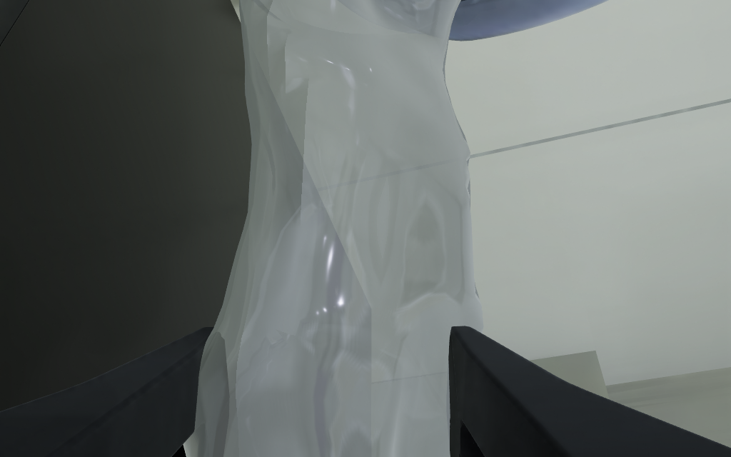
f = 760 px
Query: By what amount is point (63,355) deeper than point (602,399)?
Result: The distance from the camera to point (63,355) exceeds that to point (602,399) by 15.9 cm.
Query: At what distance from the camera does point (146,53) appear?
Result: Looking through the camera, point (146,53) is about 32.0 cm away.
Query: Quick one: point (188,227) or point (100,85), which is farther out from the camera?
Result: Of point (100,85) and point (188,227), the camera is farther from point (188,227).
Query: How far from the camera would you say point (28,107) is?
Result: From the lens, point (28,107) is about 23.3 cm away.
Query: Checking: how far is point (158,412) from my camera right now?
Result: Measured from the camera, point (158,412) is 7.6 cm away.
